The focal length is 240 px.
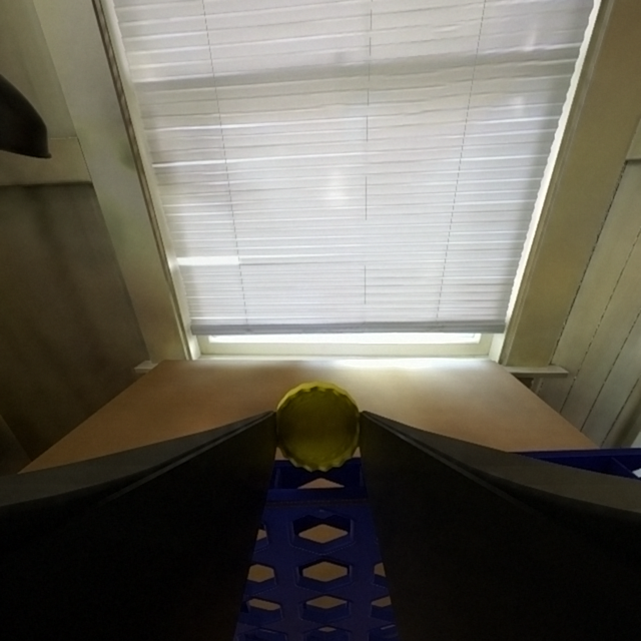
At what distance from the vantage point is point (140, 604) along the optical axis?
2.4 centimetres

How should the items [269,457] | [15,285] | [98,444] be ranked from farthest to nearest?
[15,285] > [98,444] > [269,457]

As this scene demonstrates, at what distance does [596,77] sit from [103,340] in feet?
4.25

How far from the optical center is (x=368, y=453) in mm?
69

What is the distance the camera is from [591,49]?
16.78 inches

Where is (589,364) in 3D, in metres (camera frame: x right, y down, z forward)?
(0.748, 0.121, 0.662)

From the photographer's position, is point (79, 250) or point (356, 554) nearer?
point (356, 554)

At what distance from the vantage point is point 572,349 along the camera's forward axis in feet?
2.13

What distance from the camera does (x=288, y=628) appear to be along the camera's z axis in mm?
125

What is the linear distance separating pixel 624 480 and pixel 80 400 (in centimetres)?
119.1

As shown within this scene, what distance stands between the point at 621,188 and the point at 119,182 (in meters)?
1.10

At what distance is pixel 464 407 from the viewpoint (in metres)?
0.47

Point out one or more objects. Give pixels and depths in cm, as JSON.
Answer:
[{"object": "yellow chip", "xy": [309, 415], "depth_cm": 8.5}]

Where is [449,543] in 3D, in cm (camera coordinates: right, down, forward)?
(1.6, 2.7, 2.9)

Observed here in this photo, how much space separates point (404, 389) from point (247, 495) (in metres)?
0.52

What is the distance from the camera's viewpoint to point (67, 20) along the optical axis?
44.5 cm

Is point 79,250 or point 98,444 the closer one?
point 98,444

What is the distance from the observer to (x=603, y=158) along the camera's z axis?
0.48 metres
